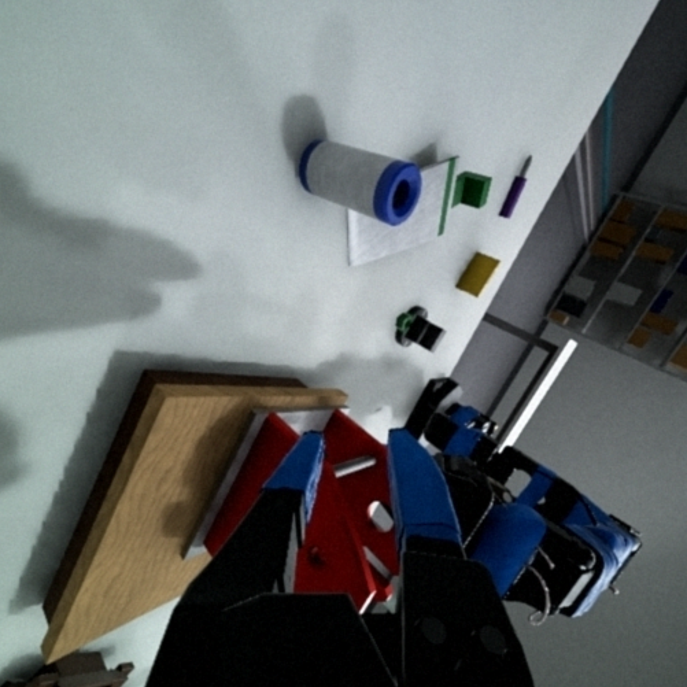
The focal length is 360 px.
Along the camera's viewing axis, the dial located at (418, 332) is 13.2 inches out.
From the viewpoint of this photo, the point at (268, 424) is 7.6 inches away.
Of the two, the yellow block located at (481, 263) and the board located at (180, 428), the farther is the yellow block.
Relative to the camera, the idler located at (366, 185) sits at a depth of 6.0 inches.
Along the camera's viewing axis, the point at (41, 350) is 5.3 inches out.
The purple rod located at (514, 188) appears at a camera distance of 14.6 inches.
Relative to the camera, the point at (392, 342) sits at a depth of 13.8 inches.
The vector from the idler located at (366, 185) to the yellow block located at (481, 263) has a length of 10.6 inches.
